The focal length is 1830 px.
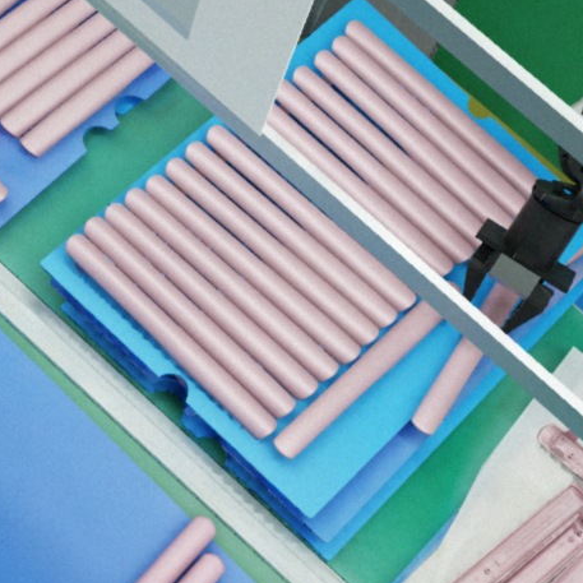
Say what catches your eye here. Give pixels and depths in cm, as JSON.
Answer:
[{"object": "pink rod", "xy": [439, 394], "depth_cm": 180.3}]

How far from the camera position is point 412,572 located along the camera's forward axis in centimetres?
179.1

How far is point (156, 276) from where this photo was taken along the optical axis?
178.5 cm

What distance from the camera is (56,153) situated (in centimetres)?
188.4

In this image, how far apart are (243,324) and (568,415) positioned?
0.544m

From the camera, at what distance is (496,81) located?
111.1 centimetres

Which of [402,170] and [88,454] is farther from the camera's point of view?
[402,170]

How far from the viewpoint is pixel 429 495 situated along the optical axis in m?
1.833

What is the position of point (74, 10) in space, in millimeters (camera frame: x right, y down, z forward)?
(-230, -298, 1932)

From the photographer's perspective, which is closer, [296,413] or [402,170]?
[296,413]

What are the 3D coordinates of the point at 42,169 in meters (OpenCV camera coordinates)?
(-0.256, -0.126, 1.874)

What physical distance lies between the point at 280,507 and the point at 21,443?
0.259m

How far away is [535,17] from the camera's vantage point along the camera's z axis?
305.2cm

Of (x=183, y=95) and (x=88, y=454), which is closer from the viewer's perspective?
(x=88, y=454)

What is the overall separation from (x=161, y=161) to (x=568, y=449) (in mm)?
503

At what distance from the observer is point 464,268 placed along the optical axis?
189.5 centimetres

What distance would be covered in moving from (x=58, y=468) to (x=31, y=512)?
0.167ft

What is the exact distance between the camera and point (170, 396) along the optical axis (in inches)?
71.61
